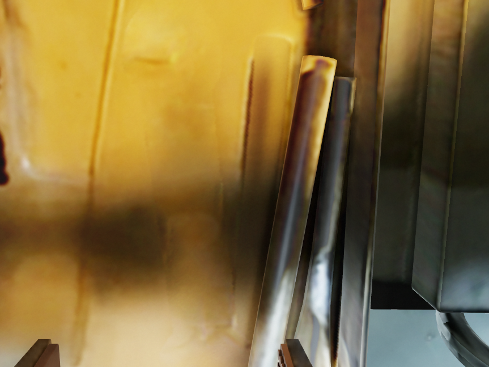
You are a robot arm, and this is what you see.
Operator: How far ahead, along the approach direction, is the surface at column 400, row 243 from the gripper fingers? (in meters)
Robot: around 0.078 meters
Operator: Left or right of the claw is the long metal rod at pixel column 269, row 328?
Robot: right
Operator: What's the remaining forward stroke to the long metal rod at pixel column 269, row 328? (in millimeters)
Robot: around 13 millimeters
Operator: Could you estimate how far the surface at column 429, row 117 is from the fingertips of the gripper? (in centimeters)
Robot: around 15.9 centimeters
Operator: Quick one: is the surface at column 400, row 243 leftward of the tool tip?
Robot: no
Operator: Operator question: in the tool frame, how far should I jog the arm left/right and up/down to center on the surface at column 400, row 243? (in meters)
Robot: right by 0.117 meters, up by 0.015 meters
